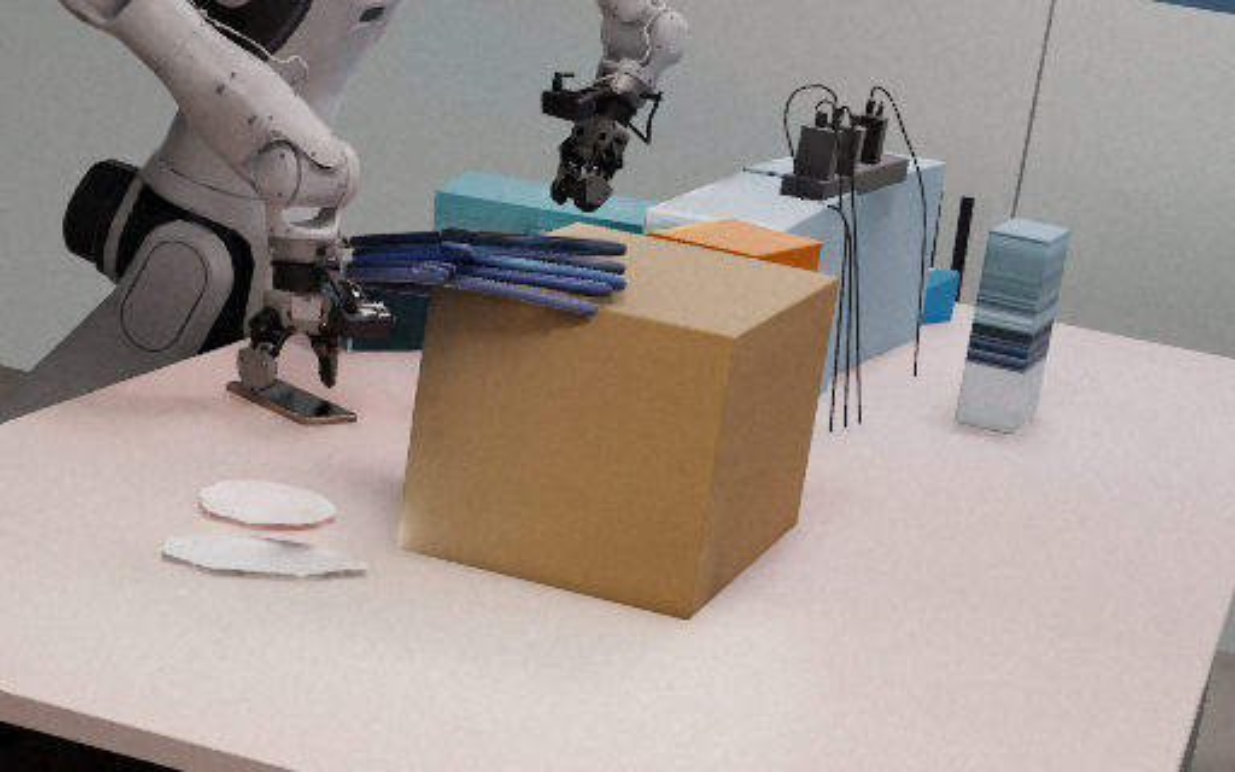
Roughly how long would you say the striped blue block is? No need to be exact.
It's 0.3m long.
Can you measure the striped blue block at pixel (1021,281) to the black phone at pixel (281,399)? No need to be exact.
Roughly 1.0m in a straight line.
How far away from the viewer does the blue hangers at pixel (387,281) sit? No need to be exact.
It's about 2.4m away.
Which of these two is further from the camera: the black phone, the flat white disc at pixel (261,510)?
The black phone is more distant.
